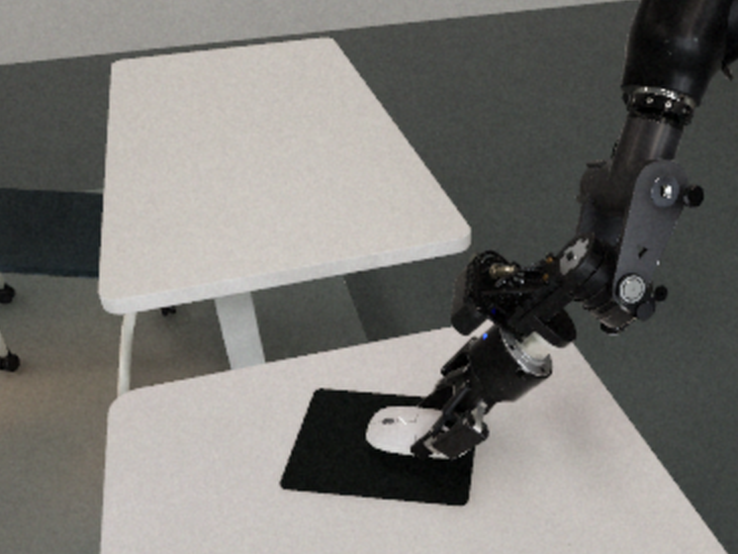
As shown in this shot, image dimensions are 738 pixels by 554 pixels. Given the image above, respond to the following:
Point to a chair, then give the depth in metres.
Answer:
(67, 237), 1.963 metres

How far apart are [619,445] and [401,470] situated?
252 mm

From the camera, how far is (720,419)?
1.856 meters

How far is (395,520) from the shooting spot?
2.493 ft

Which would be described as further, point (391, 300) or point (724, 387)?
point (391, 300)

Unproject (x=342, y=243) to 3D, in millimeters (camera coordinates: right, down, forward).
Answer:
(-41, -53, 1256)

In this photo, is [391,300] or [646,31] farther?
[391,300]

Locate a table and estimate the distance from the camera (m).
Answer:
(235, 136), 1.663 m

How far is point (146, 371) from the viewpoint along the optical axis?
2207 millimetres

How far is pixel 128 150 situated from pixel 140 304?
1.859 feet

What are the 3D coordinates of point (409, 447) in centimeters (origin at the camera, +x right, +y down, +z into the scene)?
(4.3, 18.3, 78.4)

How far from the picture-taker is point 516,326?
2.246 feet

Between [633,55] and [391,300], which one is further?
[391,300]

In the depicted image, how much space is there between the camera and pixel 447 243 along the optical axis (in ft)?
4.088

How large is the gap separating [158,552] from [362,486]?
217 mm

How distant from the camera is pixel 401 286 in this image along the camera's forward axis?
2488 millimetres

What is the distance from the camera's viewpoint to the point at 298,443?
864mm

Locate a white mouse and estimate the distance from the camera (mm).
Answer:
(401, 431), 793 mm

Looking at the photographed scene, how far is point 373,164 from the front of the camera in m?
1.506

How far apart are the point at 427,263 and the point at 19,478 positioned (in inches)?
54.61
